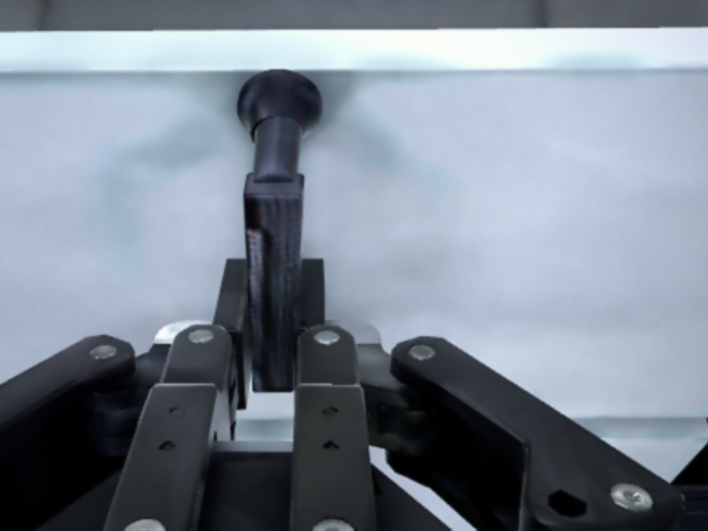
depth at the spot at pixel (90, 70): 160mm
the spot at pixel (578, 101) range from camera: 172mm
the spot at pixel (2, 511) depth estimate: 133mm
Euclidean distance the spot at pixel (90, 70) to the spot at pixel (578, 101): 108mm
the spot at pixel (80, 229) compared to the spot at pixel (347, 465), nearer: the spot at pixel (347, 465)
real distance the spot at pixel (64, 306) to the spot at pixel (393, 484): 144mm
